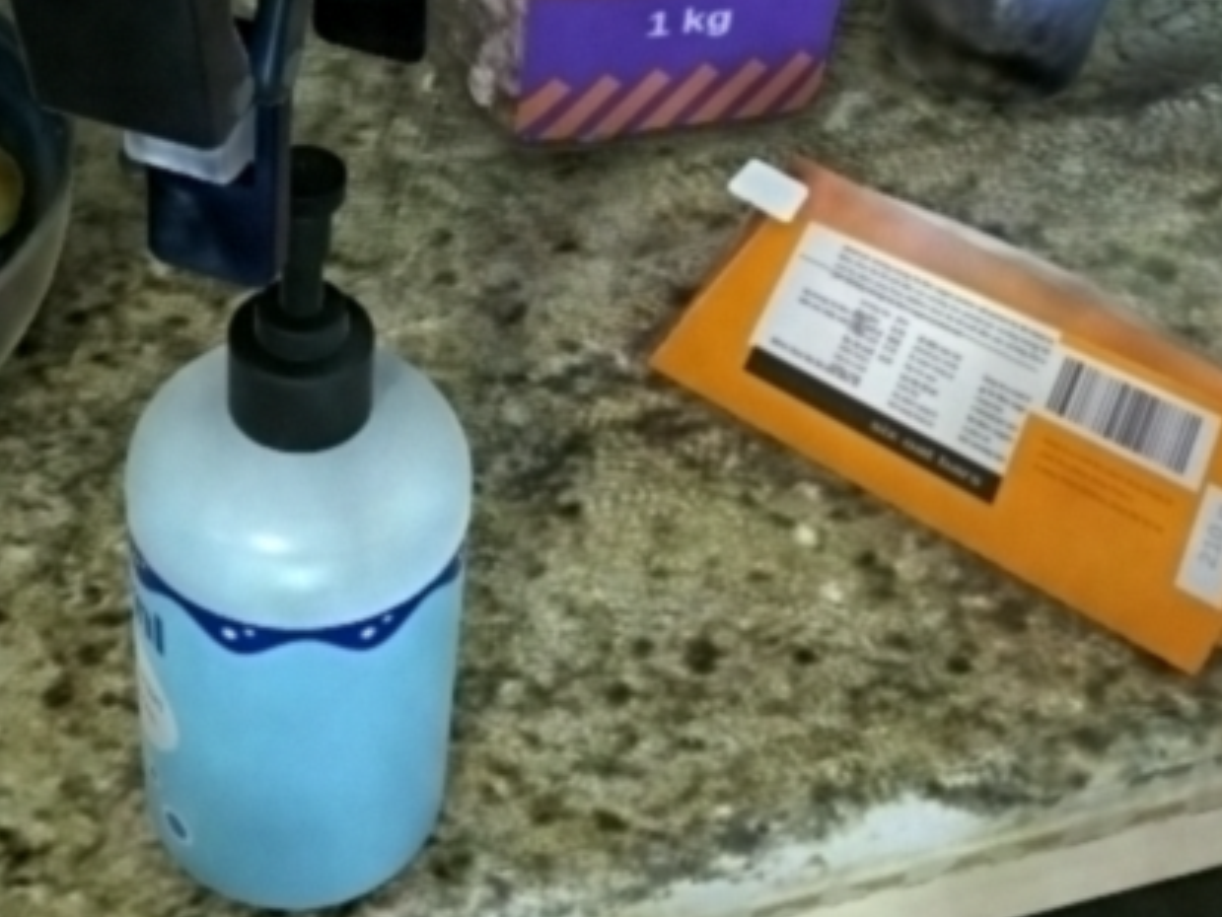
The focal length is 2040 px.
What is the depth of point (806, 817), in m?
0.467
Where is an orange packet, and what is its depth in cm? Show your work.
Pixel: (1155, 525)
Edges: (949, 536), (1092, 287)
Apparent size = √((1092 - 949)² + (536 - 287)²) = 287 px
True size ≈ 7.7 cm
Distance = focal length × true size / apparent size = 2040 × 7.7 / 287 = 54.7 cm
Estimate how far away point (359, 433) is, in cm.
37.9
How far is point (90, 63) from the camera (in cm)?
26.4
